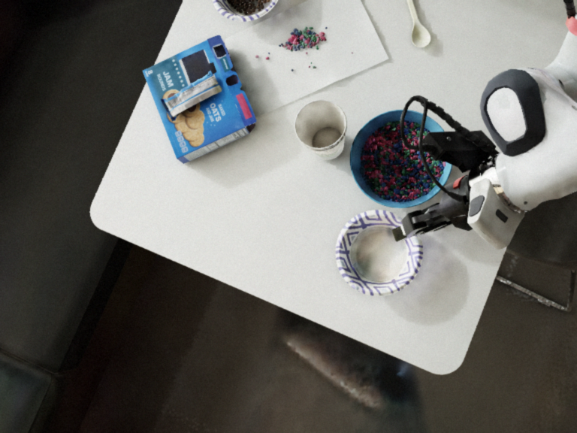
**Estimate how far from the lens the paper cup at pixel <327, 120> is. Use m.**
1.15

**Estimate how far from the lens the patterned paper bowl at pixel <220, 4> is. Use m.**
1.24

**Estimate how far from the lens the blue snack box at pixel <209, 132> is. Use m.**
1.19

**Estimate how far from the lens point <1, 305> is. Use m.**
1.53

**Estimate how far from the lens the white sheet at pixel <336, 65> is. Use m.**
1.21

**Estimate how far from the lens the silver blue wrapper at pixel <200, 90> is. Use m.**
1.19

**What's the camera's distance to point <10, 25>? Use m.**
1.60

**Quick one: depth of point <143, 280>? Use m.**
1.87

